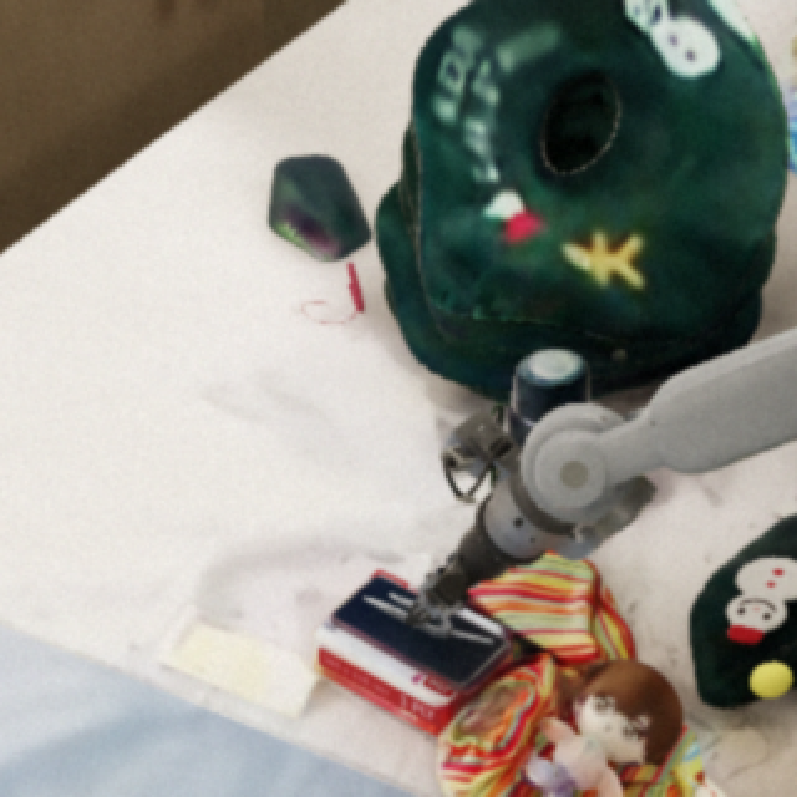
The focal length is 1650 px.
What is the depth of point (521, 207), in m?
1.862
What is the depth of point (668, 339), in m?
1.784
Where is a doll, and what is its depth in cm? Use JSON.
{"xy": [621, 716], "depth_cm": 145.8}
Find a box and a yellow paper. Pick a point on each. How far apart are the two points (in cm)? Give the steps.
Box: pixel (437, 701), depth ≈ 148.2 cm
Yellow paper: pixel (262, 661), depth ≈ 157.8 cm
Gap across the image ≈ 17.4 cm
Depth gap = 157.8 - 148.2 = 9.6 cm
Distance = √(gap across the image² + depth gap²) = √(17.4² + 9.6²) = 19.9 cm
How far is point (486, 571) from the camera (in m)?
1.395
